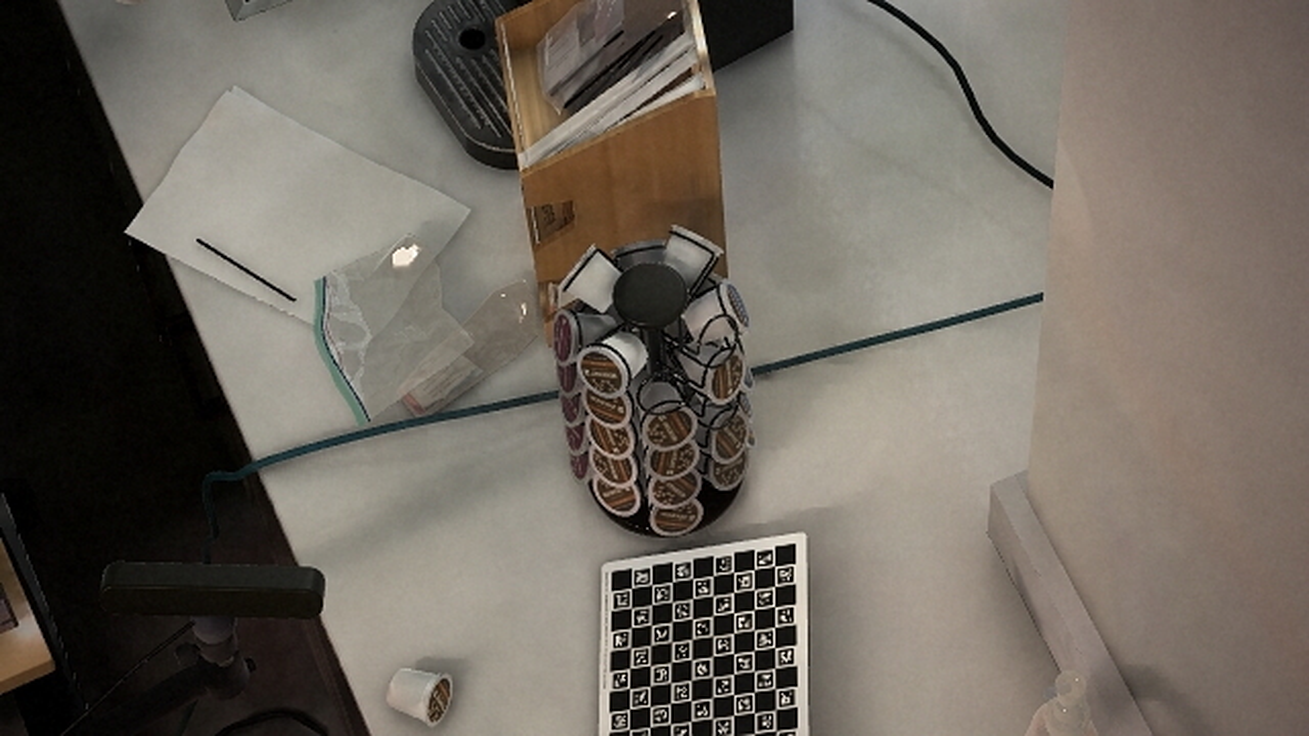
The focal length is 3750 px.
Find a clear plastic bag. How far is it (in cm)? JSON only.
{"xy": [358, 330], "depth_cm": 356.0}
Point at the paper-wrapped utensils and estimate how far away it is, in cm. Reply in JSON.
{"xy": [620, 115], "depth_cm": 328.7}
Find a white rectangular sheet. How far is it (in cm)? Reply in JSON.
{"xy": [336, 209], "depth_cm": 364.4}
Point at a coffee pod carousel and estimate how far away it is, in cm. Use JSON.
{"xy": [635, 293], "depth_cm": 320.2}
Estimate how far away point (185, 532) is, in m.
4.46
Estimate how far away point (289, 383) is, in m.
3.56
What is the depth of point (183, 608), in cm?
292.3
